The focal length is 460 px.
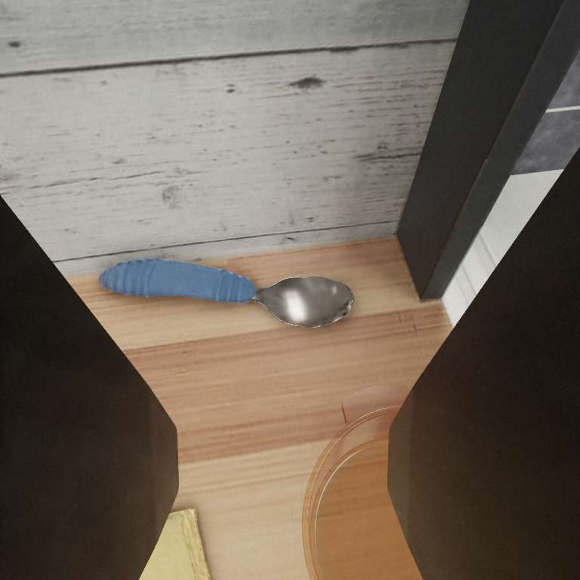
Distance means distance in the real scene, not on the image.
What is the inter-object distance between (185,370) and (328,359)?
0.07 m

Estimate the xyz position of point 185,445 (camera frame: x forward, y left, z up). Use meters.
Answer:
(0.211, 0.048, -0.071)

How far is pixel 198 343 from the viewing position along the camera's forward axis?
238mm

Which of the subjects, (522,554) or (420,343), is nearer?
(522,554)

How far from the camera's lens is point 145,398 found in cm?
6.2

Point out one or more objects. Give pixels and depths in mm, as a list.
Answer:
- spoon (321, 311): 245 mm

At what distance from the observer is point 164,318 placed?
246 mm

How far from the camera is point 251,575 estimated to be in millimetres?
185

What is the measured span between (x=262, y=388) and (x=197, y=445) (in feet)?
0.13

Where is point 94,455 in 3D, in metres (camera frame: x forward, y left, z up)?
(0.048, 0.020, -0.017)

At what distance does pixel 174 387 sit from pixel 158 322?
0.124 feet

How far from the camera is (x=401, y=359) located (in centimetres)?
23.5

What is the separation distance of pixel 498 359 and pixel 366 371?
194 millimetres

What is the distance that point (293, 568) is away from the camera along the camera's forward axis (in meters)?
0.19

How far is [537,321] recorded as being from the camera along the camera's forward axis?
0.114ft

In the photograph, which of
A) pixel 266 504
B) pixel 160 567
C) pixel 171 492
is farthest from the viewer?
pixel 266 504

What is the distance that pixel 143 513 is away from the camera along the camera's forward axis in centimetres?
6.2

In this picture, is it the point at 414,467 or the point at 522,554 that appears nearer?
the point at 522,554
